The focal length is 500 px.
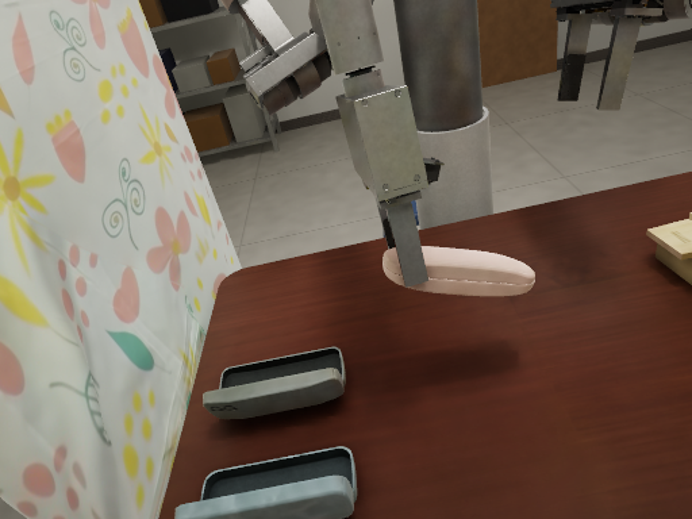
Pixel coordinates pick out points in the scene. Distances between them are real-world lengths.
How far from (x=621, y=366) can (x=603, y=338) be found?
0.05 metres

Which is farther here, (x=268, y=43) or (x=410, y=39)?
(x=410, y=39)

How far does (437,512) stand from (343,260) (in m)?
0.48

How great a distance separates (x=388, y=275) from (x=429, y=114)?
0.50 m

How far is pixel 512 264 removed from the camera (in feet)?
1.72

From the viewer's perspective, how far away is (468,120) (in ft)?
3.00

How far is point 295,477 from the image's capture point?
539mm

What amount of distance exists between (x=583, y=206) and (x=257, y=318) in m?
0.58

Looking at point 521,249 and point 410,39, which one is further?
point 410,39

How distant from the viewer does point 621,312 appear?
0.65 m

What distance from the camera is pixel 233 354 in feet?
2.41

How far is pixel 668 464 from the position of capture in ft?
1.56

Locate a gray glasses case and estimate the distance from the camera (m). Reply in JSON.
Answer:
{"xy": [306, 369], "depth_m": 0.661}

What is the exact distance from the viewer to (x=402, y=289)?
2.557 feet

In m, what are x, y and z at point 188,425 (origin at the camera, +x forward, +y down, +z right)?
(0.638, 0.209, -0.199)

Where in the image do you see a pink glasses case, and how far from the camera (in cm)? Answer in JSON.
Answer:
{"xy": [472, 272], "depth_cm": 50.6}

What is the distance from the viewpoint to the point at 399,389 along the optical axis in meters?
0.62

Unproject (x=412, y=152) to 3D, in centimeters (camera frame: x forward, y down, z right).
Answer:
(40.6, -8.6, 5.4)

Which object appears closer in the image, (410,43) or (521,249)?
(521,249)
